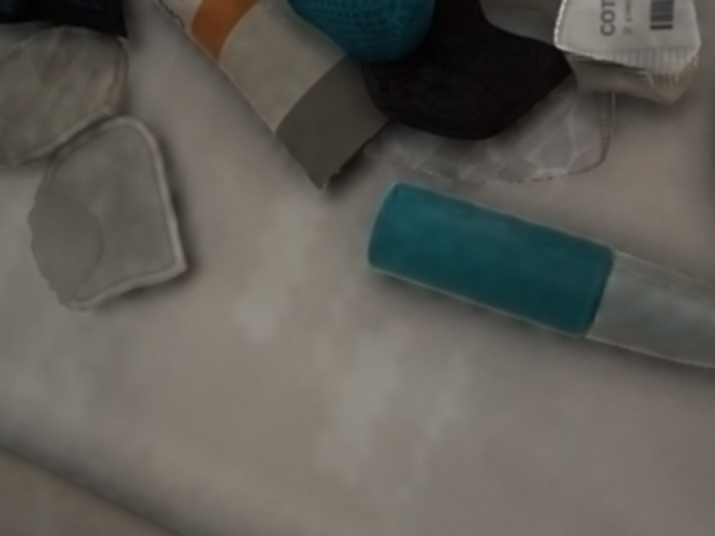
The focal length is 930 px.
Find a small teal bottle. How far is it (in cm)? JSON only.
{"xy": [451, 258], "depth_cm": 25.4}
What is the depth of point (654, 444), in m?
0.262
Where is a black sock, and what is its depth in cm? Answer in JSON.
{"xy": [466, 65], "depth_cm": 26.1}
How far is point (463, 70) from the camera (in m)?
0.260
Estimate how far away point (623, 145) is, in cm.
27.2
